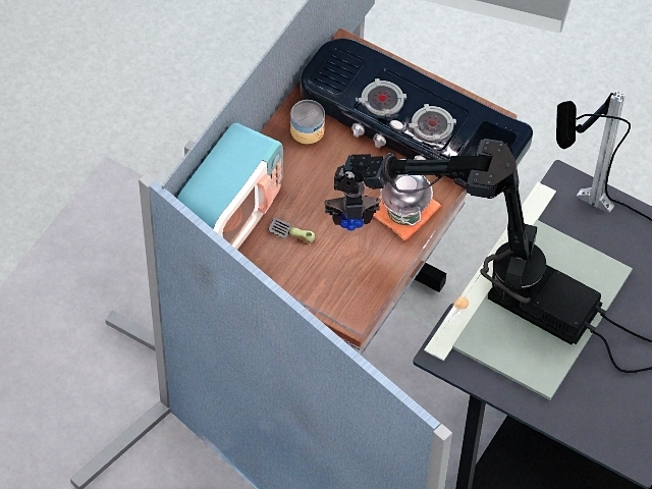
The spot at pixel <617, 76> appears at a camera distance of 5.2 m.
The camera sees the spot at pixel <457, 273> at a depth of 4.9 m.
The picture puts the spot at pixel <572, 138> at a depth of 3.9 m.
The spot at pixel <572, 138> lies at a distance from the spot at pixel <617, 76> of about 1.4 m.
The segment joining the spot at pixel <49, 0> and the spot at pixel <457, 273> has a length of 1.2 m.
How much farther the spot at pixel <49, 0> is than the spot at pixel <153, 248> from the camera: 1.1 m.
